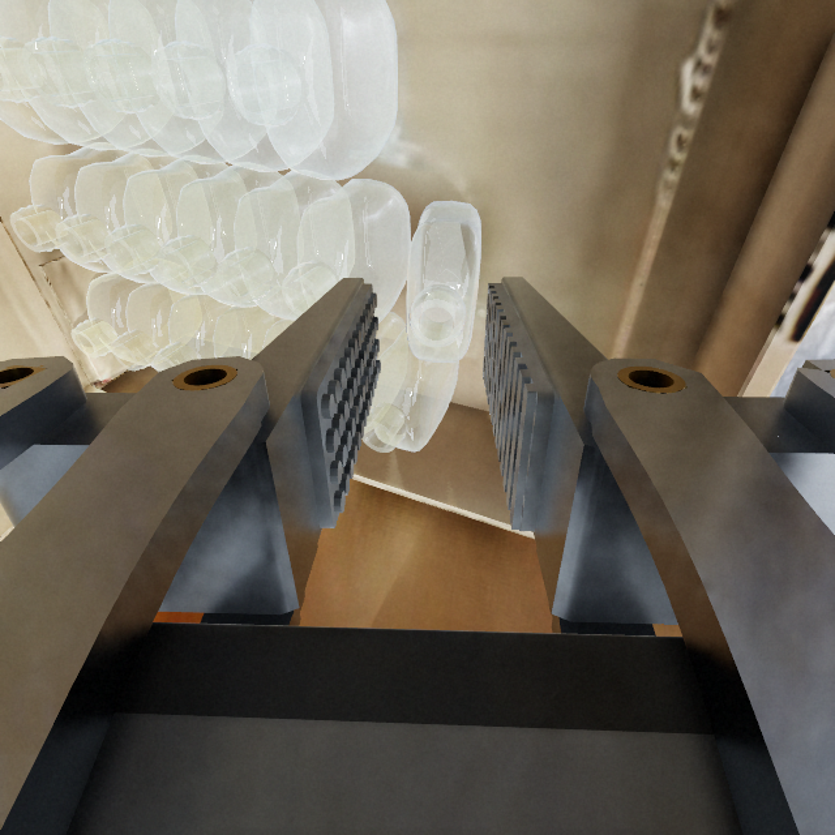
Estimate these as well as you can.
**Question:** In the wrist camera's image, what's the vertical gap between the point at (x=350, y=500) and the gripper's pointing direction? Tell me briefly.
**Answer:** Looks like 6.7cm down.

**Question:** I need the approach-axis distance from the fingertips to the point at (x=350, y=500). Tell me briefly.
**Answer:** About 2.3cm along the axis.

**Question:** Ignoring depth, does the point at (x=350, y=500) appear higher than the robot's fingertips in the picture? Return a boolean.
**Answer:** False.

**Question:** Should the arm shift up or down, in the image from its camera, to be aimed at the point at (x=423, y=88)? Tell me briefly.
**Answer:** Up, toward the point at (x=423, y=88).

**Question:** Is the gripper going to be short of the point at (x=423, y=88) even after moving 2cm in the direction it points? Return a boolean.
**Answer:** True

